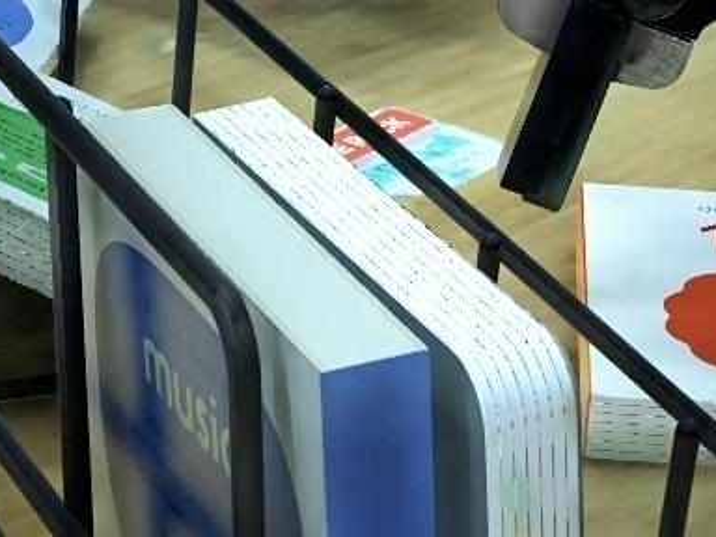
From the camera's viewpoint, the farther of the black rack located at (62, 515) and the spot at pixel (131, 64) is the spot at pixel (131, 64).
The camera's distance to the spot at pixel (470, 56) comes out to 78.4 cm.
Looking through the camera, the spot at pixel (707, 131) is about 74.8 cm away.
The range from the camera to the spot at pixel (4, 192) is 57.4 cm.
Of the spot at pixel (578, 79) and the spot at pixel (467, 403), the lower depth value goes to the spot at pixel (467, 403).
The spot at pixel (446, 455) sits 39.3 cm from the camera.
